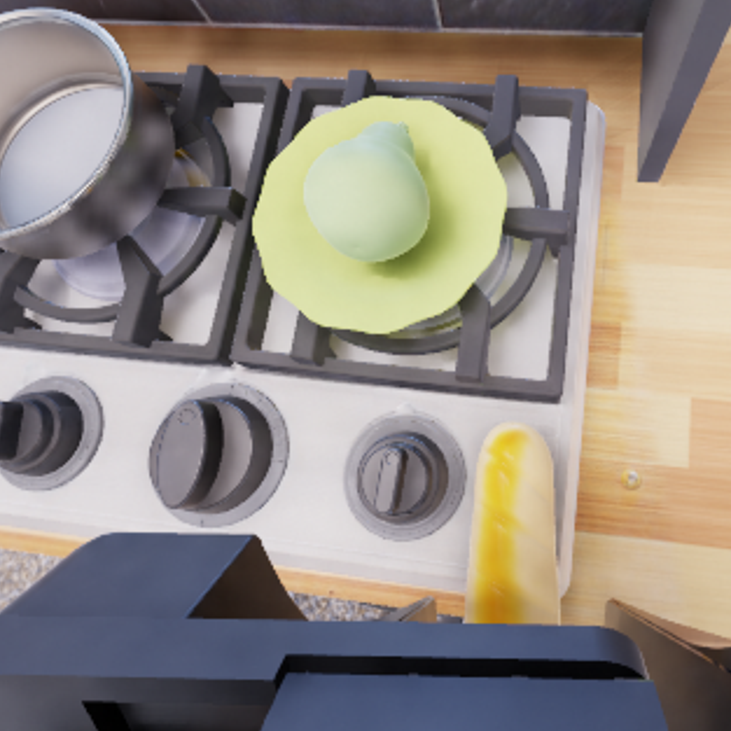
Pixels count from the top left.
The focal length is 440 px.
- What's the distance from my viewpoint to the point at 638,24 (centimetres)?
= 18.0
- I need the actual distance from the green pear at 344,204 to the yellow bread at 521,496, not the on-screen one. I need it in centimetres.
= 10.9
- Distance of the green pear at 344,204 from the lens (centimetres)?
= 14.2
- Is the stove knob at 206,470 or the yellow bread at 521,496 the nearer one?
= yellow bread
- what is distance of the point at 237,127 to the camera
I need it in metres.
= 0.242
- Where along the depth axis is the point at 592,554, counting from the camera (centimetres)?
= 15.4
